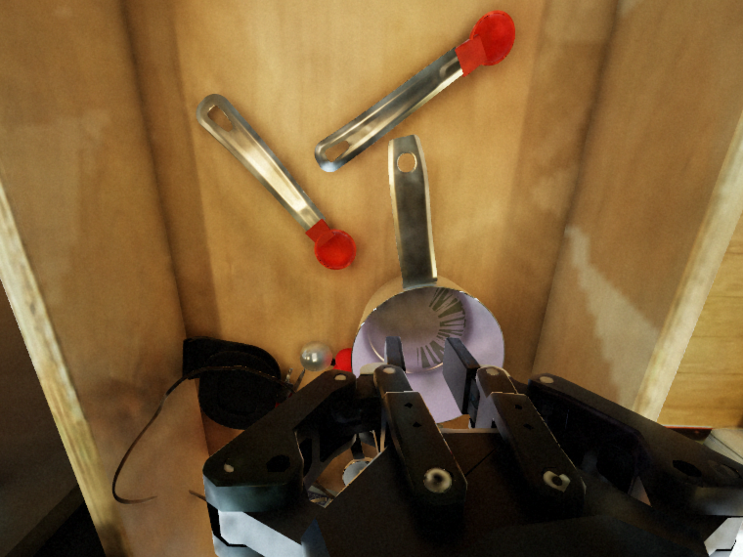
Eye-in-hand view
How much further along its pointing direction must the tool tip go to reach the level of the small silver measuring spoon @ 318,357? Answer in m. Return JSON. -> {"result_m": 0.043}
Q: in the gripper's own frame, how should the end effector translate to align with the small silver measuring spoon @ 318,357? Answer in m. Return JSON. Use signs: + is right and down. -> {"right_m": -0.061, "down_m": 0.023}
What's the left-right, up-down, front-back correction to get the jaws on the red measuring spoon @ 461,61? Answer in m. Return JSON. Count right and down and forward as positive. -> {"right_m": 0.018, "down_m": -0.141, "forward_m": 0.027}
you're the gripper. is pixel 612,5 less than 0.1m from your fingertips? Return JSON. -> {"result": false}
